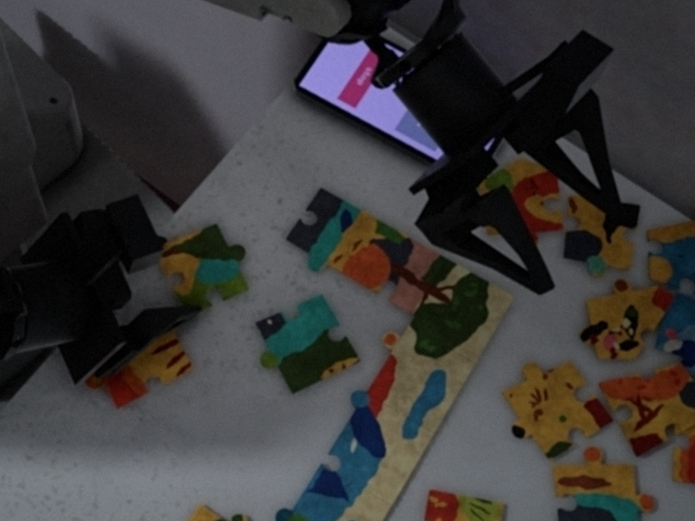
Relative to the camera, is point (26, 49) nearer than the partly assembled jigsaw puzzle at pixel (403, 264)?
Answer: no
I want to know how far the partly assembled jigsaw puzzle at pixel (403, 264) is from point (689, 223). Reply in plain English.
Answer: Roughly 22.2 centimeters.
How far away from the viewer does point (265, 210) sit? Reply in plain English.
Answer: Around 105.0 centimeters.
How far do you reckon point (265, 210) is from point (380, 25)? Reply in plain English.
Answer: Best guess: 22.6 centimeters.
